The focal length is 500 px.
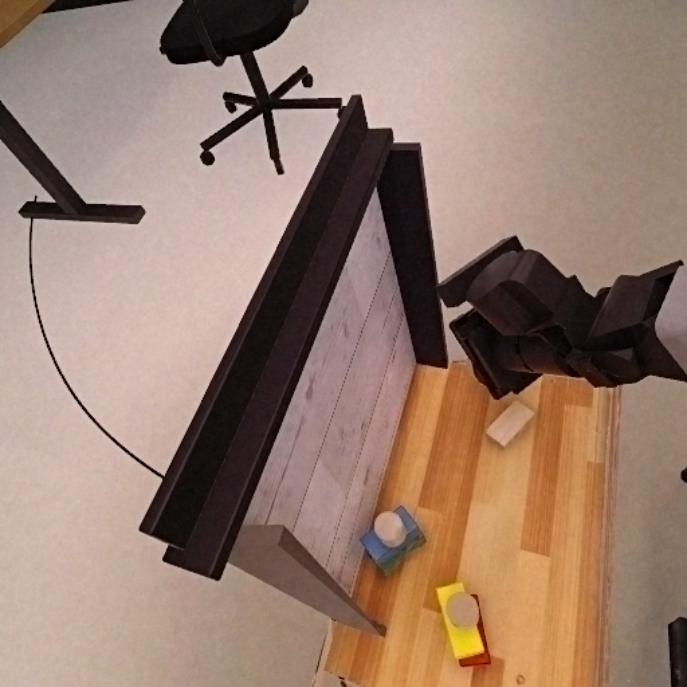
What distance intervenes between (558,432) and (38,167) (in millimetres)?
2039

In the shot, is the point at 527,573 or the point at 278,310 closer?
the point at 278,310

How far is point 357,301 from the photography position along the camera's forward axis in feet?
1.507

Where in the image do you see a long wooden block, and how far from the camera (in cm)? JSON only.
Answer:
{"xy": [511, 426], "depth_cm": 61.5}

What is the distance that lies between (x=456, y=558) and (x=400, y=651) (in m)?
0.111

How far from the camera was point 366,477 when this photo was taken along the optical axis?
562 mm

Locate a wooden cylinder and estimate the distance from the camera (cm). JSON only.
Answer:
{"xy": [464, 604], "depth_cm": 45.9}

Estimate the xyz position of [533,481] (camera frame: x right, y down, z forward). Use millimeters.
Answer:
(221, 160, 589)

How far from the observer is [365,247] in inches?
18.10

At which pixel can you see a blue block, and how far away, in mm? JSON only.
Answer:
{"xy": [375, 548], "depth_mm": 532}

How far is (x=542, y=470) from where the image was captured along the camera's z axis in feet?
1.944

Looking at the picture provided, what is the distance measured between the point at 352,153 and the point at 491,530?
1.413 ft

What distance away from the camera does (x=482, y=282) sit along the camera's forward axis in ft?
1.439

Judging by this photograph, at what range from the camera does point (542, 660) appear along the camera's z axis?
0.494 meters

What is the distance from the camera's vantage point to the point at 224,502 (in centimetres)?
26.9

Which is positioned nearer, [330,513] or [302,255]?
[302,255]

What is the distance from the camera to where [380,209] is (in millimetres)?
483

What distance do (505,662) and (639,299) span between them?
0.377 meters

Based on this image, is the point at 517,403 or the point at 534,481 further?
the point at 517,403

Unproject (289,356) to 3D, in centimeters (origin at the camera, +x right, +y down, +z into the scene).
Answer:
(-3.4, 0.8, 31.3)
